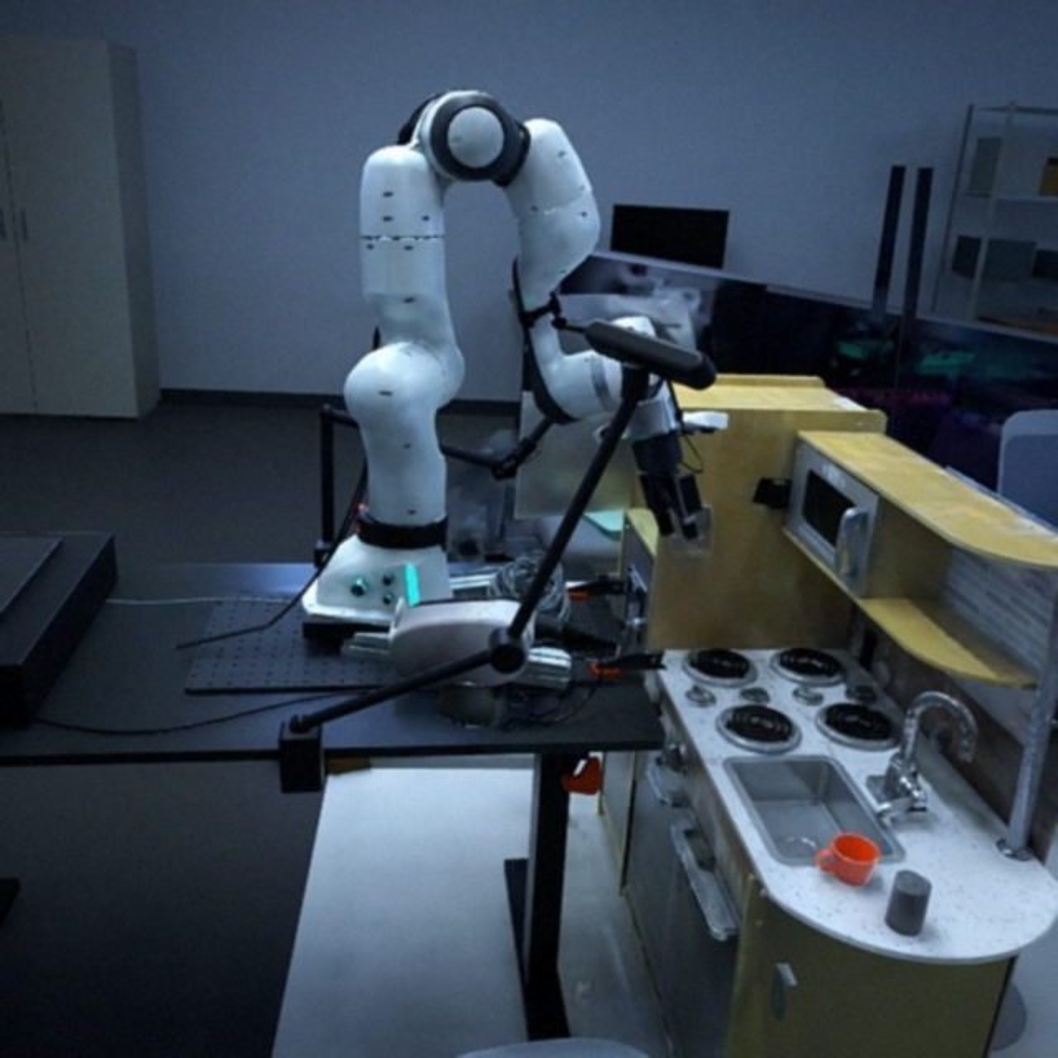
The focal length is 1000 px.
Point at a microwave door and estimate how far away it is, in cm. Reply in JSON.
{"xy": [829, 518], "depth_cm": 163.1}
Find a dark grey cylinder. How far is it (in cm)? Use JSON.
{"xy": [911, 916], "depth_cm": 117.3}
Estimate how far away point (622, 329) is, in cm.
100.9
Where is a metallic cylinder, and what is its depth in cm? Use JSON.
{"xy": [463, 713], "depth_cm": 130.5}
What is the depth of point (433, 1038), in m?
1.688
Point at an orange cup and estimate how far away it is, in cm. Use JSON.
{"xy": [857, 865], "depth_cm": 124.3}
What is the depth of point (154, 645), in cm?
147.6
